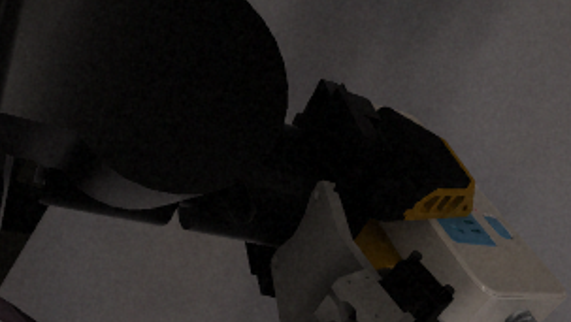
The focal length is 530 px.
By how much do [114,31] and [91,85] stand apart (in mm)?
14

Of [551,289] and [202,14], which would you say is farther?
[551,289]

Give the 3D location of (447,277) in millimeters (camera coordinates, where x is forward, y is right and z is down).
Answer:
(242, 75, 54)

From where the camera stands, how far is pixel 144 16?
12.9 cm

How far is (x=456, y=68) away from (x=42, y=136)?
1.146ft

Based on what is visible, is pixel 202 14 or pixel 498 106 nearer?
pixel 202 14

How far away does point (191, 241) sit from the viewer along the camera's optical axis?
1.420 feet

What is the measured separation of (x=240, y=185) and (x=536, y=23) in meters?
0.356

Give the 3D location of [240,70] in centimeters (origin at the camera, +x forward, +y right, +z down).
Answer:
(13.8, -1.1, -2.3)

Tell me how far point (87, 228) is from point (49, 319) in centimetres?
8.2

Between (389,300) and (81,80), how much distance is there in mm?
109

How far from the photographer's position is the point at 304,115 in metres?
0.256

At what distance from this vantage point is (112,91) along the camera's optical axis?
4.86 inches

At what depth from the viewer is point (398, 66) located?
426mm

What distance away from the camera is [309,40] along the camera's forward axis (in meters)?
0.450

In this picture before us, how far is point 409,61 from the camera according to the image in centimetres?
42.5

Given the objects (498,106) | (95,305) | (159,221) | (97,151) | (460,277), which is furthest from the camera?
(95,305)

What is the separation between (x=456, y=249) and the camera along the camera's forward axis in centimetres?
24.4

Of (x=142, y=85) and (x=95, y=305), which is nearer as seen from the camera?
(x=142, y=85)

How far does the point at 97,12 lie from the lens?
12.5 centimetres

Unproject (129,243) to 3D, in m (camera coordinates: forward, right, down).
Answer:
(0.446, -0.131, 0.070)

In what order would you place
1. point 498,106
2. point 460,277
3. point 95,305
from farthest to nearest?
point 95,305 → point 498,106 → point 460,277

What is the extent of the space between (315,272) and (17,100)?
0.124 metres
